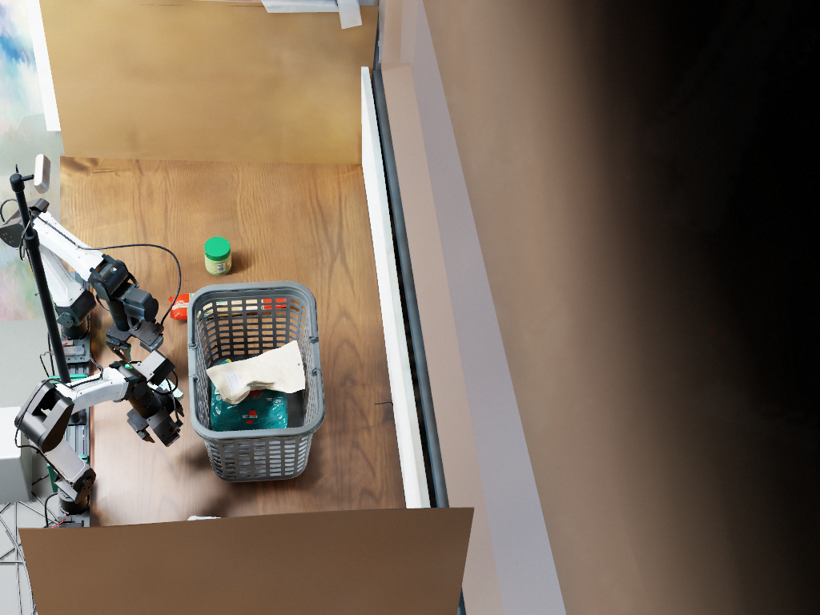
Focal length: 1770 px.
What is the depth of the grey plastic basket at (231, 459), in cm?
418.4
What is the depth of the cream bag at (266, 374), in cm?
420.4
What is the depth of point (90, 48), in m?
4.454
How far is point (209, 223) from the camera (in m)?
4.681
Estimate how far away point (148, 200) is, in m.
4.720
